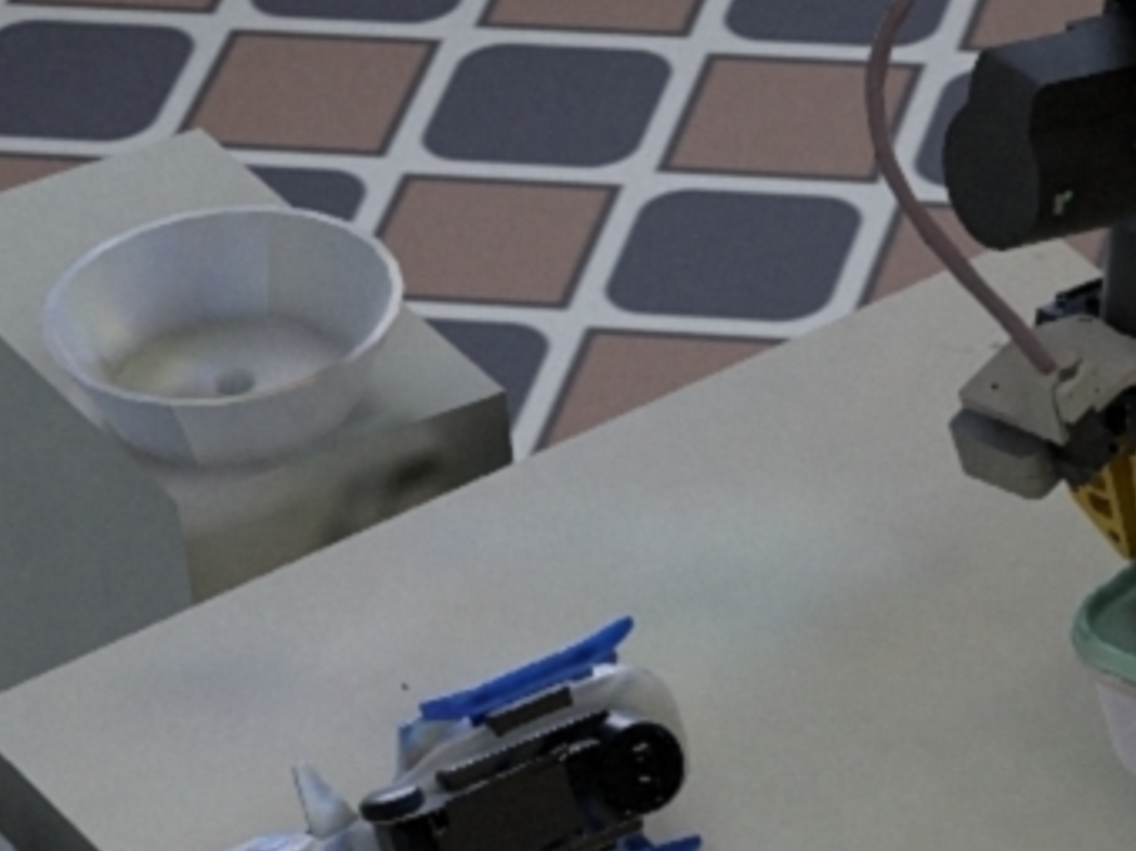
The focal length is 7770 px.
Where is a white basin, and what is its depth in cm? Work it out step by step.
Location: (279, 283)
Opposite edges: (57, 359), (398, 311)
Apparent span = sqrt((398 - 57)**2 + (359 - 311)**2) = 344 px
Actual span ~ 16.1 cm
Distance = focal length * actual span / apparent span = 7770 * 16.1 / 344 = 363.7 cm
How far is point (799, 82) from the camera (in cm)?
485.8
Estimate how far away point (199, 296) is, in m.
3.691
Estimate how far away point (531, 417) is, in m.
4.575
